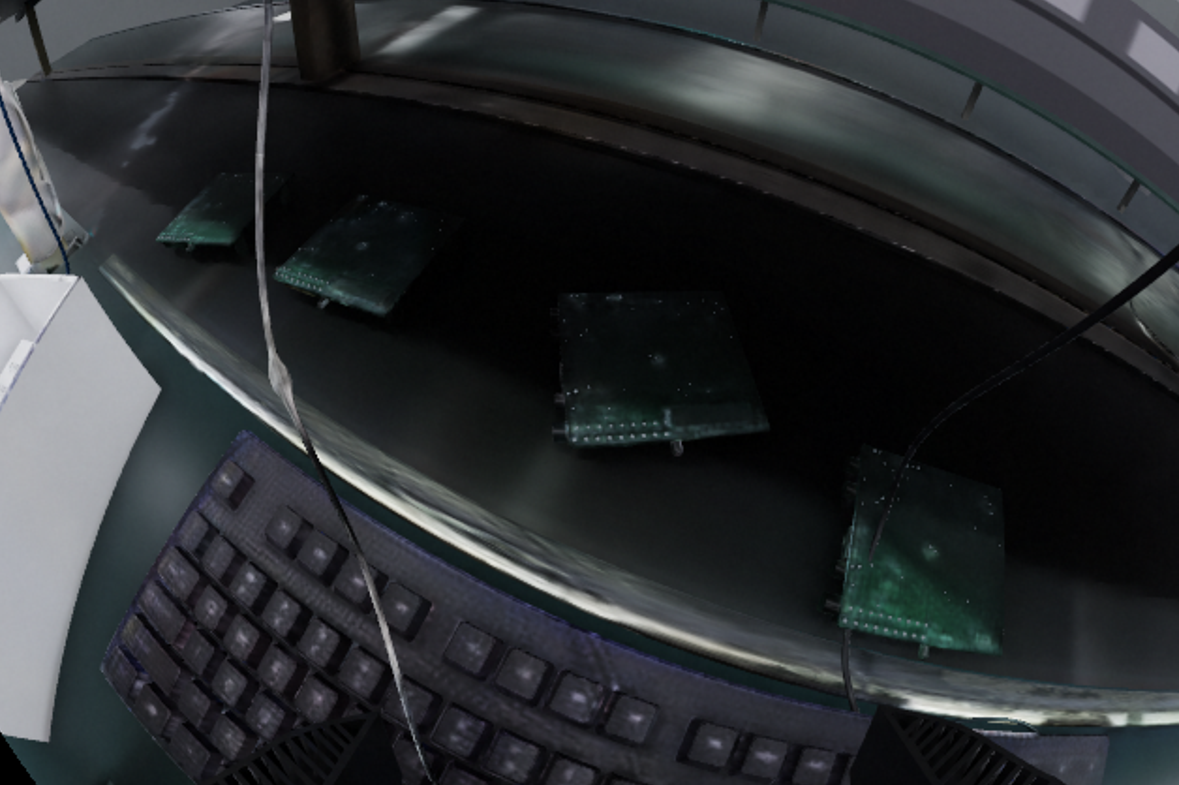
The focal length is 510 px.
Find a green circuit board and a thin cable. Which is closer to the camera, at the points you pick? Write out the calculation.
Green circuit board: at (605, 369), depth ≈ 23.5 cm
Thin cable: at (286, 387), depth ≈ 10.2 cm
Compare the depths: 10.2 < 23.5
Closer to the camera: thin cable
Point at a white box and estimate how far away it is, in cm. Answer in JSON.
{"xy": [61, 400], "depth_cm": 13.0}
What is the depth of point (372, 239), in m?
0.28
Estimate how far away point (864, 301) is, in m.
0.33
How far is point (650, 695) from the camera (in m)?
0.14
